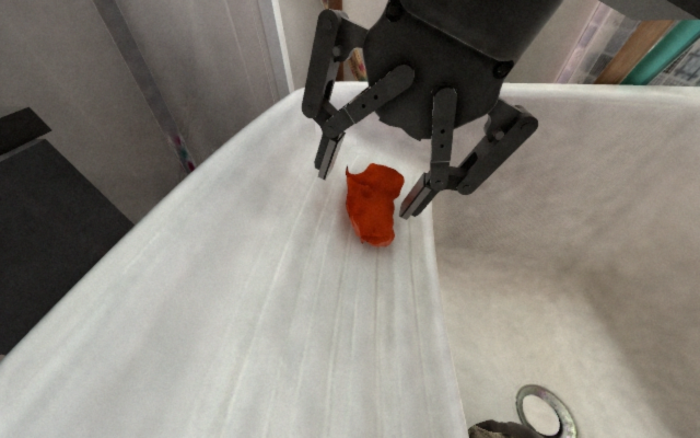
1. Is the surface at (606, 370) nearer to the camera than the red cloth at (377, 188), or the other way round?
The red cloth at (377, 188).
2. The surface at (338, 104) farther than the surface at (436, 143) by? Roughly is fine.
Close to 0.13 m.
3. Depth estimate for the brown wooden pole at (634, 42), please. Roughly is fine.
The camera is 0.24 m from the brown wooden pole at (634, 42).
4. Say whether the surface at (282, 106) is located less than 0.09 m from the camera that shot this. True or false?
False.
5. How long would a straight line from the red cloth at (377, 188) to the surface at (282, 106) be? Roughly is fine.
Just about 0.12 m.
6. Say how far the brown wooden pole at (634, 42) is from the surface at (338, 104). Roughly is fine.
Around 0.30 m.
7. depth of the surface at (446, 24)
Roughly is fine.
Its depth is about 0.10 m.
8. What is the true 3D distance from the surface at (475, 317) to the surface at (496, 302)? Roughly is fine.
Close to 0.05 m.
